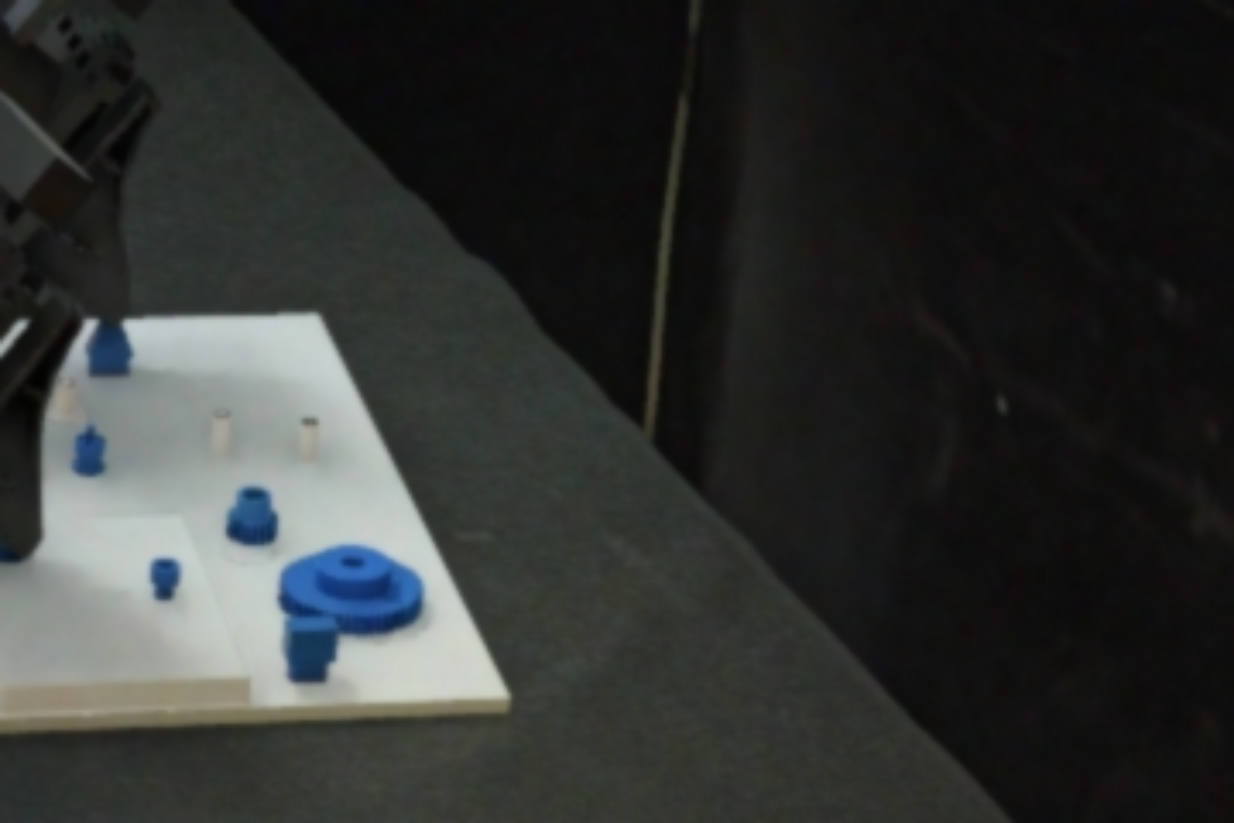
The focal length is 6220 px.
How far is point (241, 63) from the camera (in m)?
3.212
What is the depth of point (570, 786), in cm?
255.7
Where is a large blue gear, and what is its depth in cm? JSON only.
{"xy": [358, 591], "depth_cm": 265.3}
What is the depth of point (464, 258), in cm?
300.5
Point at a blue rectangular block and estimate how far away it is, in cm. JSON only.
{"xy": [303, 653], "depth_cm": 259.6}
